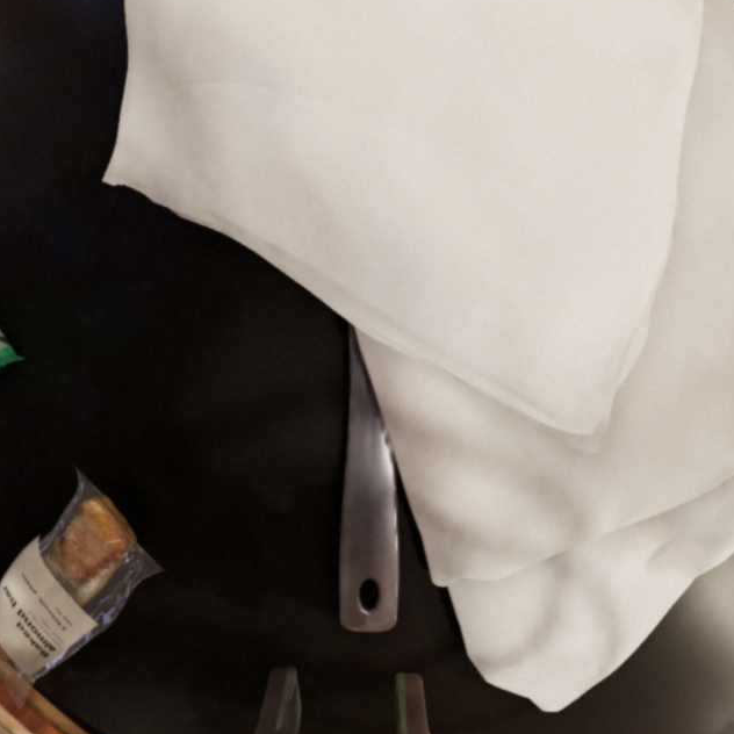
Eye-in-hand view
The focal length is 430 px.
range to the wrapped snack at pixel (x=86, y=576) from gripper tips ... 8.9 cm.
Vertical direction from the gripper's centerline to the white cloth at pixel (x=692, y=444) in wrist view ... Up.
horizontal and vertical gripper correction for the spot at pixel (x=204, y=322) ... Left by 4.2 cm, then up by 9.9 cm.
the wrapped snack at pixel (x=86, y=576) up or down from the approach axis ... Up.
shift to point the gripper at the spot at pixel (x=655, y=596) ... Right by 11.3 cm, then up by 0.3 cm.
